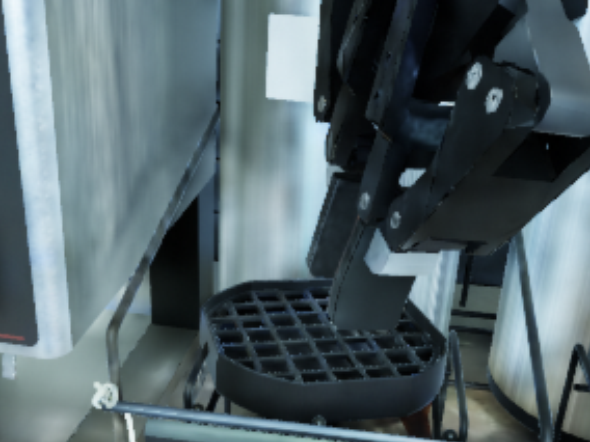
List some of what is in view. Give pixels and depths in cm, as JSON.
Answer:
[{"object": "drip tray grid", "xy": [414, 357], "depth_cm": 33.8}]

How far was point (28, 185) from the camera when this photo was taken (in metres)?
0.277

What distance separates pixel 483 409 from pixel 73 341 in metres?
0.284

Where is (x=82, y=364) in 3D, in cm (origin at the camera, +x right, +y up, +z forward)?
(-14.1, -9.5, 50.1)

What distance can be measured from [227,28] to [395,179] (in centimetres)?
24.1

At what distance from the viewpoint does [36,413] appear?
447 mm

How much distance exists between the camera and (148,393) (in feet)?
1.497

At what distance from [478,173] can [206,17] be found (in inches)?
13.19

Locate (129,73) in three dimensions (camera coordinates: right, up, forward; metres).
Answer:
(-0.074, 0.065, 0.349)

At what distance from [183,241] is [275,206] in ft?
0.368

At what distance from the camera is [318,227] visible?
0.252 m

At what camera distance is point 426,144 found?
0.203m

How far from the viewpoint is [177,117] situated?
42.9cm

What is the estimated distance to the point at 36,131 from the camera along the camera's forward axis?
0.890 ft

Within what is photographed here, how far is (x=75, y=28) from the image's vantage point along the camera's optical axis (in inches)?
11.36
